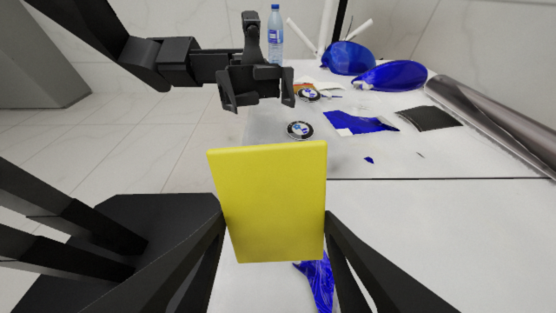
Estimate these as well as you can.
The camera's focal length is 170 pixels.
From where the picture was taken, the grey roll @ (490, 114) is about sixteen inches away.
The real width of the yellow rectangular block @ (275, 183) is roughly three inches.
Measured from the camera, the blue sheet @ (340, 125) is eighteen inches away.
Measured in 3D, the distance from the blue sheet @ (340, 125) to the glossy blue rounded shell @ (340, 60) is sixteen inches.
